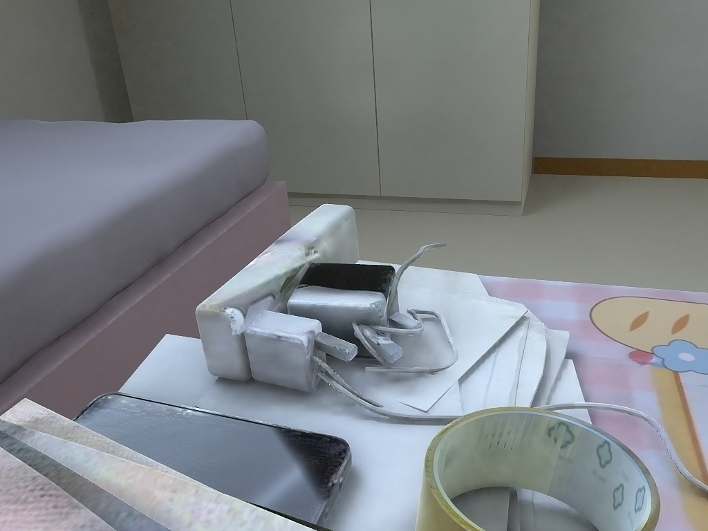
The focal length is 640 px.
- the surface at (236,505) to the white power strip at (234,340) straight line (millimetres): 210
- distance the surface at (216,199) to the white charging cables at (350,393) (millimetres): 1272
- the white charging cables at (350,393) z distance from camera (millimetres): 351
